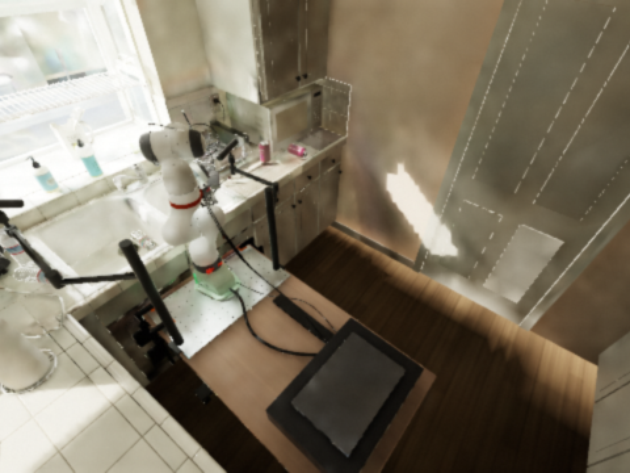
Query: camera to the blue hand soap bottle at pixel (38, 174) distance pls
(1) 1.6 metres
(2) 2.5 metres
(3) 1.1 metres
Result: 1
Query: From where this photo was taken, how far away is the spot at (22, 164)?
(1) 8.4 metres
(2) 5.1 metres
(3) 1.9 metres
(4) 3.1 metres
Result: 3
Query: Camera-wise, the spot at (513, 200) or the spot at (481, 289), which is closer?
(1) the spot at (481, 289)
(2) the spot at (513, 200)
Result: 2
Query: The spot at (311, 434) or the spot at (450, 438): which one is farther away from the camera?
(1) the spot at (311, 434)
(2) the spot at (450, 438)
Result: 2
